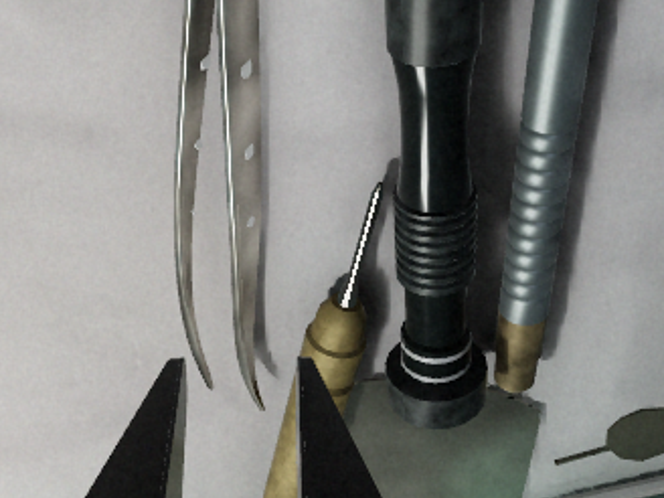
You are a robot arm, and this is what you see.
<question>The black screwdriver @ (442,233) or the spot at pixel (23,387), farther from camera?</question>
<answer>The spot at pixel (23,387).</answer>
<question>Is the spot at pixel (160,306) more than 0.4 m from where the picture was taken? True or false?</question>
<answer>False.</answer>
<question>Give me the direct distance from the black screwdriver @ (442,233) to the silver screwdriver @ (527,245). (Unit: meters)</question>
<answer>Roughly 0.017 m.</answer>
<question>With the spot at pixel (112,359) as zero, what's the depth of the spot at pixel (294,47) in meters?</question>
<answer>Roughly -0.038 m.</answer>
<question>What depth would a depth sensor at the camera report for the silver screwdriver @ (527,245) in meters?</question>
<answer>Roughly 0.166 m.</answer>
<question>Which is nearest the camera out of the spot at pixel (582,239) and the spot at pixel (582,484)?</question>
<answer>The spot at pixel (582,239).</answer>
